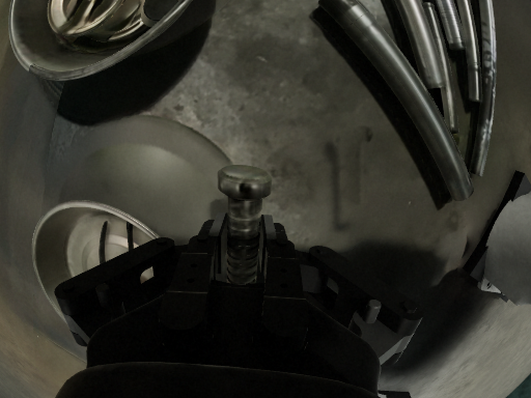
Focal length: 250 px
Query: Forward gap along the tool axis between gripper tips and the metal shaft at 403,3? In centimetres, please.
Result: 7.2 centimetres
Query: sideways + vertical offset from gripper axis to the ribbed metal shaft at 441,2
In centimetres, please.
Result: Right 20.8 centimetres; up 22.4 centimetres
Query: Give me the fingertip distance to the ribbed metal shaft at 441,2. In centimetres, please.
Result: 31.5 centimetres
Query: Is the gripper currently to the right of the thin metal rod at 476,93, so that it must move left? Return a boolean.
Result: False
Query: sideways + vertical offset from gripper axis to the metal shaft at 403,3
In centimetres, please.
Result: Right 15.2 centimetres; up 20.1 centimetres
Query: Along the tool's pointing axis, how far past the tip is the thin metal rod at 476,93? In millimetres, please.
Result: 76 millimetres
